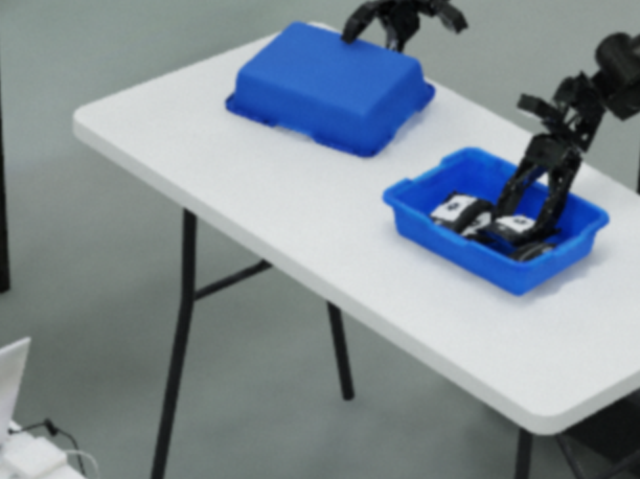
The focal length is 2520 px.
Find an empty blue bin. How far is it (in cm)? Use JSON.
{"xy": [294, 73], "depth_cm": 445.0}
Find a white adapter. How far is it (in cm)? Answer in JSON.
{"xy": [46, 458], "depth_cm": 366.5}
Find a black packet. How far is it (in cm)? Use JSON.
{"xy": [520, 225], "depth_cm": 412.6}
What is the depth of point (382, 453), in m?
4.930
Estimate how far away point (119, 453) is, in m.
4.868
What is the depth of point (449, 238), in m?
4.059
